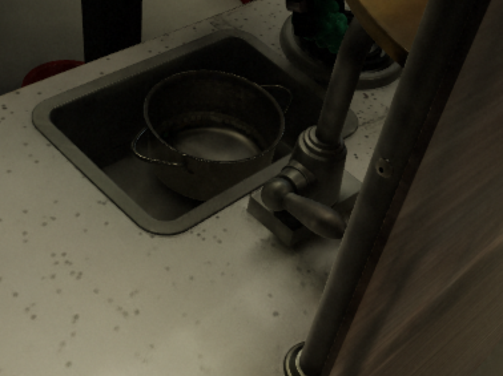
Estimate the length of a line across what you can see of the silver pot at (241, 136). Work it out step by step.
True size ≈ 12.6 cm
Edges: (143, 112), (273, 154)
Apparent size = √((273 − 143)² + (154 − 112)²) = 137 px
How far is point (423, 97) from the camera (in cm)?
30.8
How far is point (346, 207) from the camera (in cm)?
60.4
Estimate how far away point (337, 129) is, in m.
0.53
